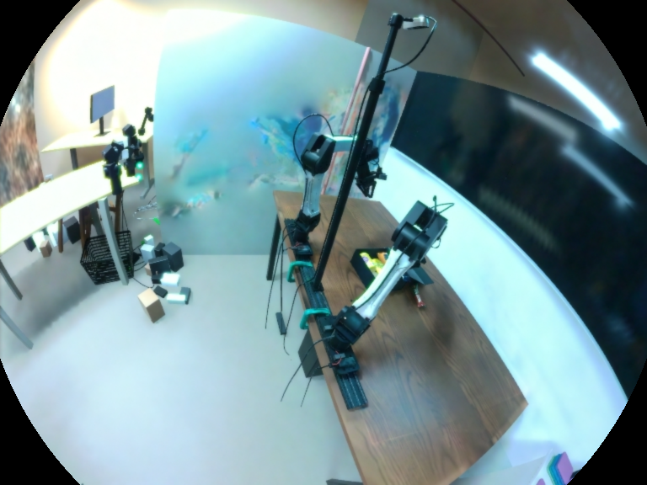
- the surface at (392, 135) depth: 166cm
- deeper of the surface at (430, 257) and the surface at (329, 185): the surface at (329, 185)
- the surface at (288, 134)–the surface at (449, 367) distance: 155cm
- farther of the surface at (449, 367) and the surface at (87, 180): the surface at (87, 180)
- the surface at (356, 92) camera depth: 136cm
